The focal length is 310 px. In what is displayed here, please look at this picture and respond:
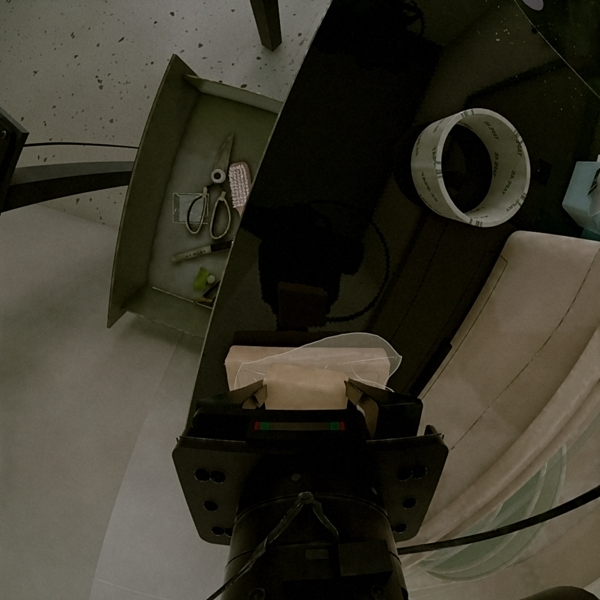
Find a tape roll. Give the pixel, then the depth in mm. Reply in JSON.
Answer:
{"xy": [504, 169], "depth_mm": 182}

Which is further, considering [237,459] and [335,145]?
[335,145]

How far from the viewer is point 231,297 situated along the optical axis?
0.792 feet

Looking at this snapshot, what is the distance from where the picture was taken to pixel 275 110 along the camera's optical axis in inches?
16.38

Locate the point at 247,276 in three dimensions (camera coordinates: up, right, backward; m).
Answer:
(0.018, -0.040, -0.235)

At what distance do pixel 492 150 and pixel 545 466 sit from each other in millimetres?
239

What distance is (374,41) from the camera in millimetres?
163

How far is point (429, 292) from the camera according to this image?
242 mm

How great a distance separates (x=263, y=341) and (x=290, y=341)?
2.3cm

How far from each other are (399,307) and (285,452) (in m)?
0.181

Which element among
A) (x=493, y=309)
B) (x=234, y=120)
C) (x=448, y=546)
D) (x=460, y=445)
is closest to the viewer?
(x=448, y=546)

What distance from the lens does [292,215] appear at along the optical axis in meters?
0.216

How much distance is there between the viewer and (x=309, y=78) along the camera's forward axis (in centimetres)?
17.6

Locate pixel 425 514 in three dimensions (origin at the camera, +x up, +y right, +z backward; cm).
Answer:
(-9.4, 5.5, -10.5)

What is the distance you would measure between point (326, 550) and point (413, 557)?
185mm

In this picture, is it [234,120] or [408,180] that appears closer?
[408,180]

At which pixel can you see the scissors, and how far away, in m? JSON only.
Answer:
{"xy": [219, 173], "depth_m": 0.457}

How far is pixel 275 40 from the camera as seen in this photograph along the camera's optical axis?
0.626 meters

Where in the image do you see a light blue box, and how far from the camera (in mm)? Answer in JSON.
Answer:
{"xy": [580, 187], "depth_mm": 183}

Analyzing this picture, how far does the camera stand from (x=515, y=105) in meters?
0.176
